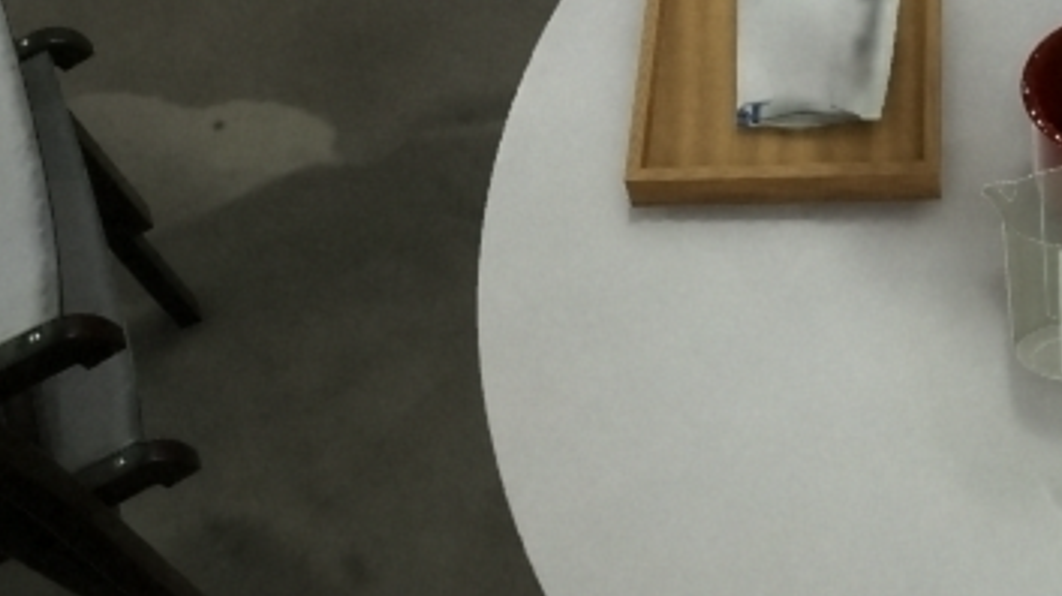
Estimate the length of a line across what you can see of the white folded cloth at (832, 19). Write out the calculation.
True size ≈ 9.3 cm
Opposite edges: (737, 19), (896, 19)
Size in the image = 896 - 737 = 159 px
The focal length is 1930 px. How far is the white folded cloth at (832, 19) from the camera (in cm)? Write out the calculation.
Depth = focal length × true size / size in the image = 1930 × 9.3 / 159 = 112.9 cm
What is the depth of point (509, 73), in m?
2.113
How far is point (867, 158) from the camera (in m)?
1.053
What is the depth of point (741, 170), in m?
1.038
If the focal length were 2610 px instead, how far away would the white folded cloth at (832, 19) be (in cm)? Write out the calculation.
Depth = focal length × true size / size in the image = 2610 × 9.3 / 159 = 152.7 cm
